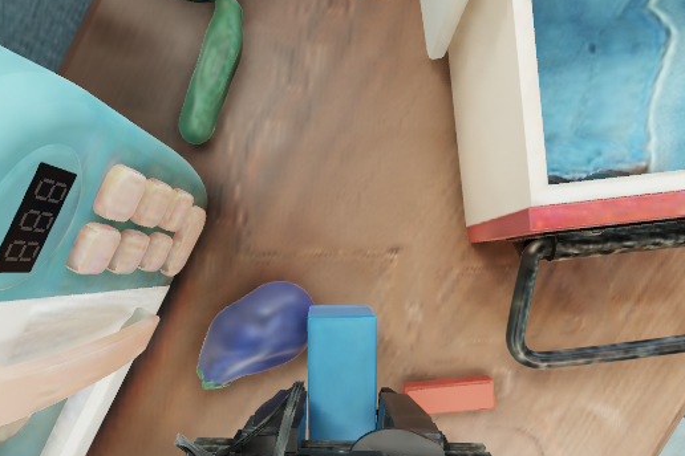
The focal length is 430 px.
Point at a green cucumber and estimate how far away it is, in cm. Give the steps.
Pixel: (203, 78)
Endpoints: (192, 142), (237, 1)
Size in the image = √((237 − 192)² + (142 − 1)²) = 148 px
Physical size ≈ 7.5 cm
Depth = focal length × physical size ÷ size in the image = 430 × 7.5 ÷ 148 = 21.8 cm
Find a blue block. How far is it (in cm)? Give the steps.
Pixel: (347, 358)
Endpoints: (307, 372), (376, 372)
Size in the image = 376 − 307 = 69 px
Physical size ≈ 2.8 cm
Depth = focal length × physical size ÷ size in the image = 430 × 2.8 ÷ 69 = 17.4 cm
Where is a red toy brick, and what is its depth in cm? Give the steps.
Pixel: (440, 402)
Endpoints: (447, 379), (450, 412)
Size in the image = √((450 − 447)² + (412 − 379)²) = 33 px
Physical size ≈ 1.7 cm
Depth = focal length × physical size ÷ size in the image = 430 × 1.7 ÷ 33 = 22.2 cm
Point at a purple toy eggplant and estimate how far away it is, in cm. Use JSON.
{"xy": [258, 345], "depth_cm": 20.2}
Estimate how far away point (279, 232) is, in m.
0.238
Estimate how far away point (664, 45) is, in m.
0.176
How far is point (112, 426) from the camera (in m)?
0.247
